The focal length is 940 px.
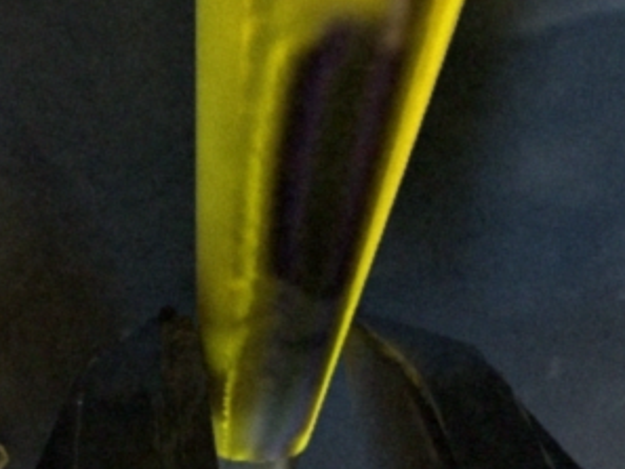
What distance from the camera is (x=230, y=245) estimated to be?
0.08 m

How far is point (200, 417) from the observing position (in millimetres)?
70

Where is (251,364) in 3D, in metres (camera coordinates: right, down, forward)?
(-0.006, 0.013, 0.093)

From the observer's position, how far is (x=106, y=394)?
0.07 meters

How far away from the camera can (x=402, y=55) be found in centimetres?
6.9

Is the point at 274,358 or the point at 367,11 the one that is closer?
the point at 367,11

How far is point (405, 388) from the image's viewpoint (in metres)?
0.08

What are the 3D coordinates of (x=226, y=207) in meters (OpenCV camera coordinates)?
(-0.007, -0.002, 0.078)

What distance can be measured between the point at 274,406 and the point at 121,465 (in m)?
0.03

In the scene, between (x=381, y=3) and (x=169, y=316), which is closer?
(x=381, y=3)

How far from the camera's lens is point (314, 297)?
8.7 cm

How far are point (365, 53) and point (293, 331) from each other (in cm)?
3.1

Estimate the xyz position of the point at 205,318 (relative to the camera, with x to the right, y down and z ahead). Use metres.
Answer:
(-0.010, 0.008, 0.090)

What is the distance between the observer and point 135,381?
76mm

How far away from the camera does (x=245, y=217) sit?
79mm

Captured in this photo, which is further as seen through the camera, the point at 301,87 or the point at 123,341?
the point at 123,341

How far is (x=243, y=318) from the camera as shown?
0.09 metres

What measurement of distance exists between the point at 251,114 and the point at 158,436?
2.5 centimetres
